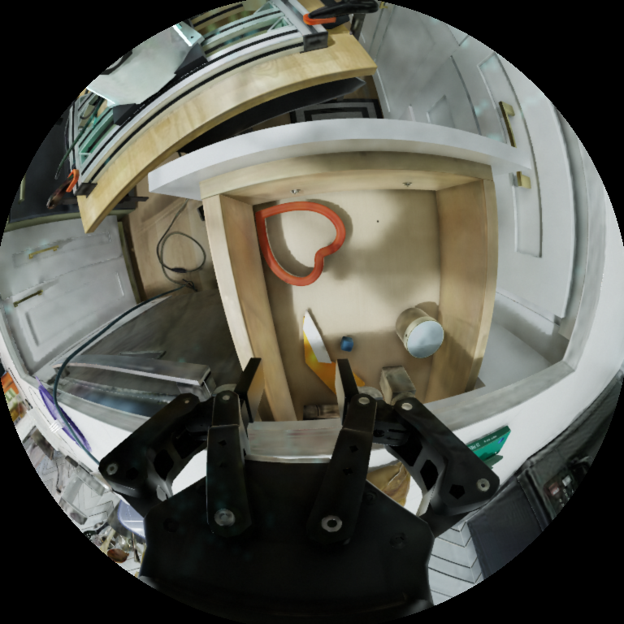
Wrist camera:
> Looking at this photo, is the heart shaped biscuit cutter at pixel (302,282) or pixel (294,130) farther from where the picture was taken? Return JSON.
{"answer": "heart shaped biscuit cutter at pixel (302,282)"}
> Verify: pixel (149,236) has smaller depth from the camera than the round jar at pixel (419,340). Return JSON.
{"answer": false}
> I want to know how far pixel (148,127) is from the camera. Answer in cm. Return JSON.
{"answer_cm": 19.2}
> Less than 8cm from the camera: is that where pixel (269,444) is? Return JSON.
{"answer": false}
